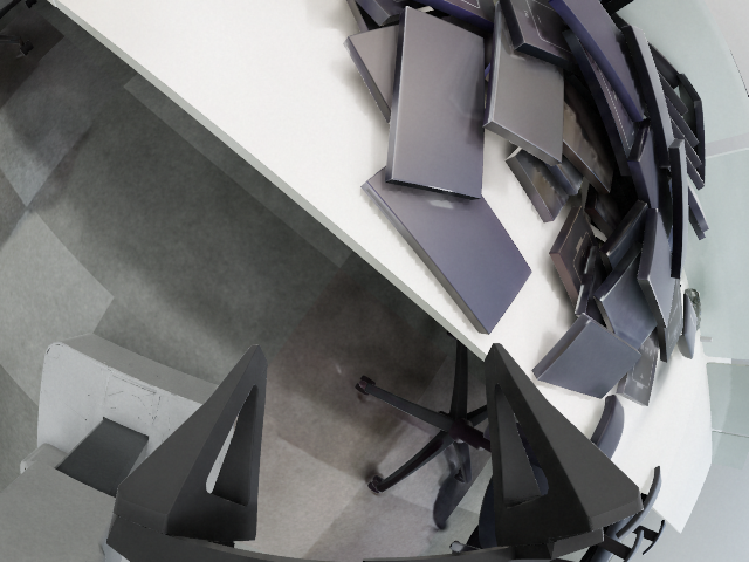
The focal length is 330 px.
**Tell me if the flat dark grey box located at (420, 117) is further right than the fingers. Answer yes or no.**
Yes.

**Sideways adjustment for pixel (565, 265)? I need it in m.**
Right 0.223 metres.

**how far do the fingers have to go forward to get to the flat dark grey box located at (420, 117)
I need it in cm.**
Approx. 21.9 centimetres.

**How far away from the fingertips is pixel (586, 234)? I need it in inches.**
Approx. 15.0 inches.

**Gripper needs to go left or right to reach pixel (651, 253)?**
Right.

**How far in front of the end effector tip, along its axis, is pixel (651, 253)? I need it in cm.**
Approx. 15.2 centimetres.

